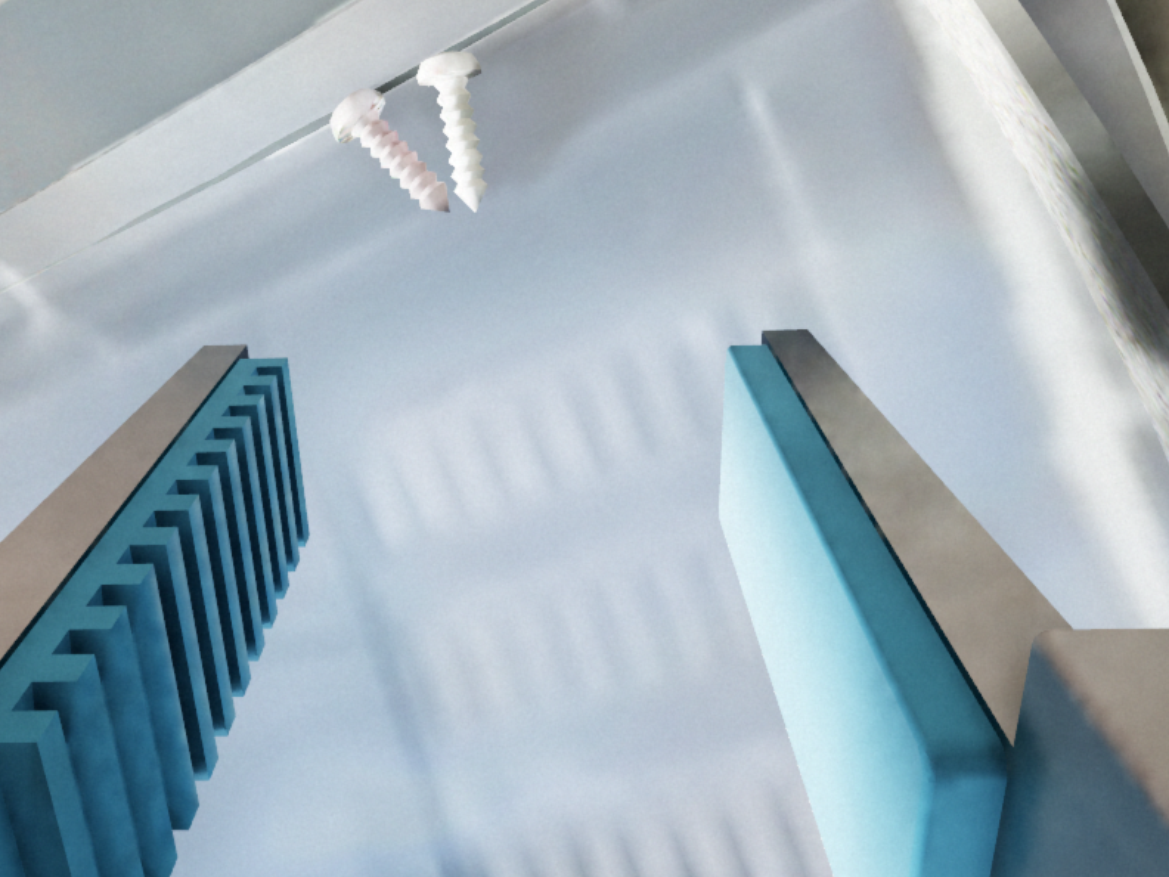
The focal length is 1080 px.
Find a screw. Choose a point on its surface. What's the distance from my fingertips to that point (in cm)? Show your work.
Where the fingertips would meet: at (505, 437), depth ≈ 8.9 cm
Screw: at (359, 107), depth ≈ 12.3 cm
Forward = object depth - fingertip depth = 12.3 - 8.9 = 3.4 cm
Right of the fingertips ≈ -1.7 cm
Down from the fingertips ≈ -3.7 cm
Total distance = sqrt(forward^2 + right^2 + down^2) = sqrt(3.4^2 + (-1.7)^2 + (-3.7)^2) = 5.3 cm
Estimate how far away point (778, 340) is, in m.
0.083
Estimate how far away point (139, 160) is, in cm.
13.4
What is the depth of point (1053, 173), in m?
0.089
